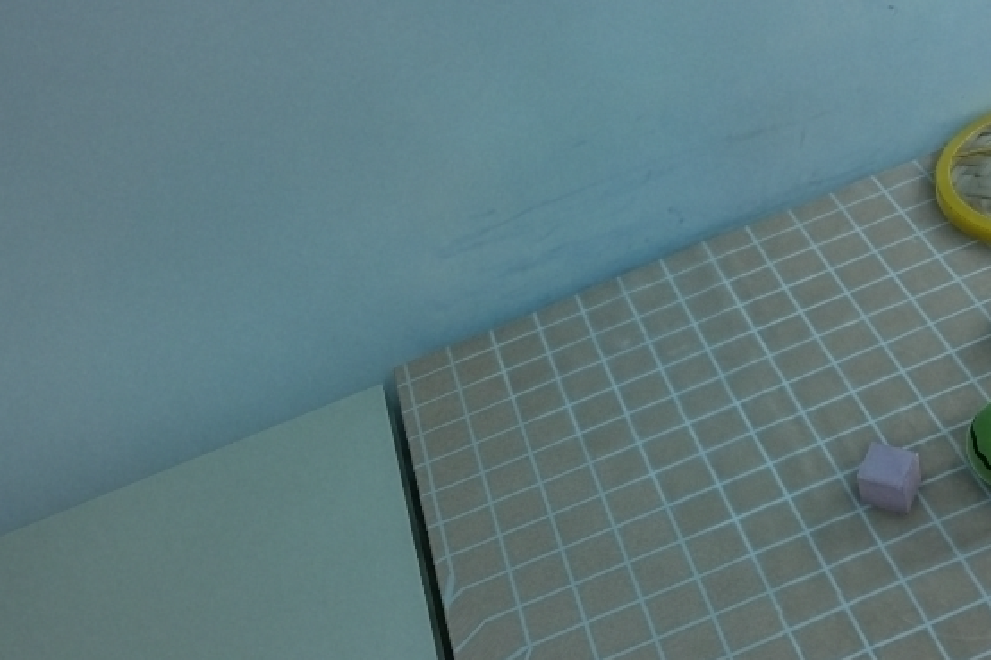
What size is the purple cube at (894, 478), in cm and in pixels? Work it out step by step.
Physical size ≈ 5.2 cm
Edges: (858, 469), (919, 485)
Apparent size = √((919 - 858)² + (485 - 469)²) = 63 px
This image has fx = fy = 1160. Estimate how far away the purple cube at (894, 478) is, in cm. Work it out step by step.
Depth = focal length · physical size / apparent size = 1160 · 5.2 / 63 = 95.7 cm
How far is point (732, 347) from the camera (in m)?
1.099
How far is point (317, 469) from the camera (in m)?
1.135
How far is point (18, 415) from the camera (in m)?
1.106
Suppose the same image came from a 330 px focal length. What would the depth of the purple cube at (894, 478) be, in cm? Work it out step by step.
Depth = focal length · physical size / apparent size = 330 · 5.2 / 63 = 27.2 cm
